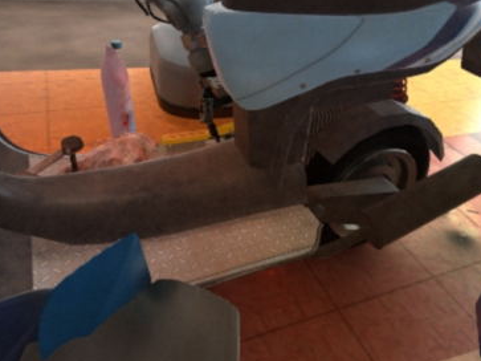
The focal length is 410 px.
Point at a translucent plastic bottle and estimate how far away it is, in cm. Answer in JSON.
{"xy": [121, 96], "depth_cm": 131.2}
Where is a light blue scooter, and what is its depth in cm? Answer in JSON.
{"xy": [263, 35], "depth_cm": 61.0}
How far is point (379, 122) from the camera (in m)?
0.848
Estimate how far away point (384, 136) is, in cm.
88.3
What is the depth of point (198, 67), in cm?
86.7
